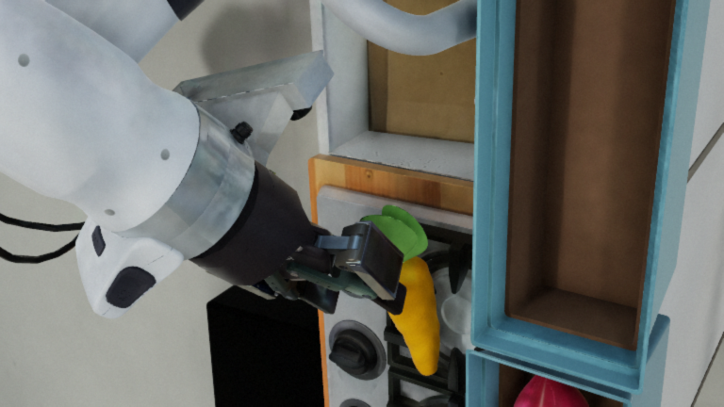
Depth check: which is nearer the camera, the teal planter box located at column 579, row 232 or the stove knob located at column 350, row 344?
I'd say the teal planter box.
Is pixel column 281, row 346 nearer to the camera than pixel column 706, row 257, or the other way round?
Pixel column 706, row 257 is closer to the camera.
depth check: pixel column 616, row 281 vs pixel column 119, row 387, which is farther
Pixel column 119, row 387 lies farther out.
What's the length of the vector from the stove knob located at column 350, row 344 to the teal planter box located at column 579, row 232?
Close to 11.8 inches.
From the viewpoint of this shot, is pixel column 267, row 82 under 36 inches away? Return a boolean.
true
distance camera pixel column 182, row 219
Close to 18.5 inches.
